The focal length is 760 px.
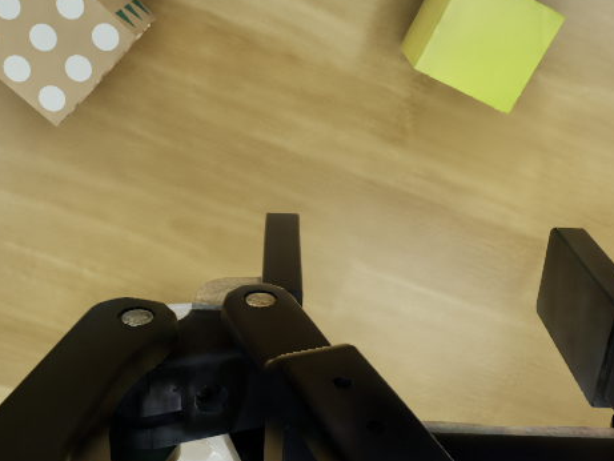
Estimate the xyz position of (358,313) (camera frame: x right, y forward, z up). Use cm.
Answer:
(1.6, 23.6, -2.6)

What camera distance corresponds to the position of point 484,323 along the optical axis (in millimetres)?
239

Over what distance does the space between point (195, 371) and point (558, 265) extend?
83 mm

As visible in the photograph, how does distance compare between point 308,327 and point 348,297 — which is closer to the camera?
point 308,327

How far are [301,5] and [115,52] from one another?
0.172 ft

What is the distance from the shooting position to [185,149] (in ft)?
0.70

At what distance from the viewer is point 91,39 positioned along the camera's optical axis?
17.1cm

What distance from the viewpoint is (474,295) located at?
23.4 cm

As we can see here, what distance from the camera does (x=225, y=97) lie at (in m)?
0.21

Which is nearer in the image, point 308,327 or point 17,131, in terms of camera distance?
point 308,327

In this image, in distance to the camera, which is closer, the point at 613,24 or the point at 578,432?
the point at 578,432

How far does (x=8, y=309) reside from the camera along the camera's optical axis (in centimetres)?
23.3

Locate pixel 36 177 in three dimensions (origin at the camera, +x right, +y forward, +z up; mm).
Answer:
(-76, 215, 15)

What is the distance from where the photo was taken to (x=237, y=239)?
0.737ft

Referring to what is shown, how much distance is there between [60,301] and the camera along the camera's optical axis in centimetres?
23.2

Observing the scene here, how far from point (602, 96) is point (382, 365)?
105 mm

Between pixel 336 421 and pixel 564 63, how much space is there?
0.502 feet

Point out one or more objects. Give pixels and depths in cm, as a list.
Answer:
- yellow cube (502, 29): 17.6 cm
- small puzzle cube (76, 9): 16.8 cm
